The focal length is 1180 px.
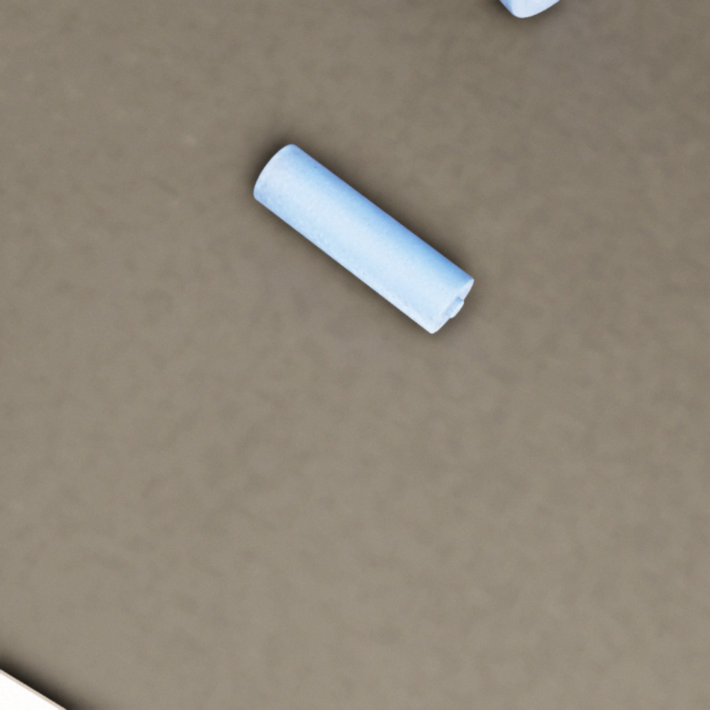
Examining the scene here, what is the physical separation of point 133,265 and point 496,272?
0.263ft

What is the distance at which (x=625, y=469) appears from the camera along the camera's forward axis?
9.82 inches

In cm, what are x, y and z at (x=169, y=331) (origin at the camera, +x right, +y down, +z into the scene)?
(-4.0, -0.5, 25.6)

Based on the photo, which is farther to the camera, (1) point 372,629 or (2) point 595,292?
(2) point 595,292

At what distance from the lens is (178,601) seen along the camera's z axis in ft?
0.789

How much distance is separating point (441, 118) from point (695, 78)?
60 millimetres

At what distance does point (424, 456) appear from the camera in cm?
24.9

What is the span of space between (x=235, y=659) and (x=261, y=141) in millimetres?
114

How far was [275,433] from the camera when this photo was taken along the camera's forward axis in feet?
0.822

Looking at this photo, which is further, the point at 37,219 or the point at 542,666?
the point at 37,219

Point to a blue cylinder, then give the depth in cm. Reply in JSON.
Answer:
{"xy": [363, 249], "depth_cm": 24.7}

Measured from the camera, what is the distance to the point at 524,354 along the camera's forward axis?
0.256m

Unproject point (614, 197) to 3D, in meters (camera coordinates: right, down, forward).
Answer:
(0.059, -0.035, 0.267)

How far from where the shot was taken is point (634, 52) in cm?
27.7

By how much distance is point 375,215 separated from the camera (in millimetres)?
249

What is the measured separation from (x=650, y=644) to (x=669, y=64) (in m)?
0.132

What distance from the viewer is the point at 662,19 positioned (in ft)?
0.917
